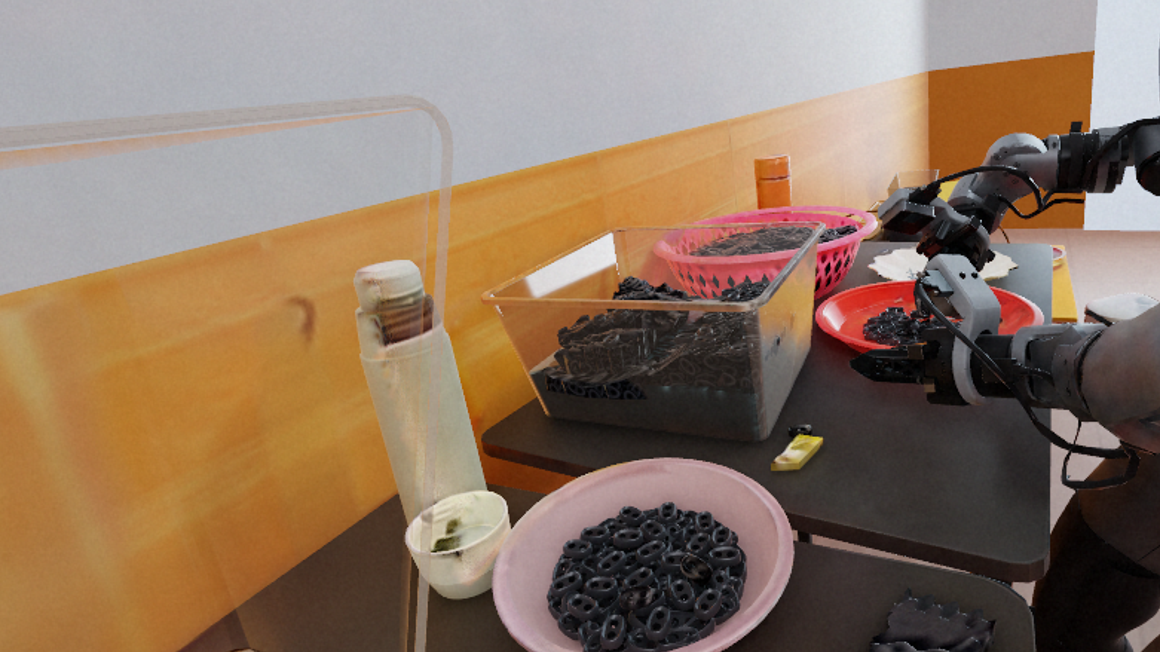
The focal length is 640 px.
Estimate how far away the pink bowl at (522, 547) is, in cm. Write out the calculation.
Physical size ≈ 18.7 cm
Edges: (496, 604), (791, 530)
Apparent size = √((791 − 496)² + (604 − 530)²) = 304 px
Depth = focal length × physical size / apparent size = 640 × 18.7 / 304 = 39.4 cm
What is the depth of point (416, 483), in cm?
47.3
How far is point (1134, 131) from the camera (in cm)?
65.4
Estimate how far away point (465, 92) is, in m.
0.64
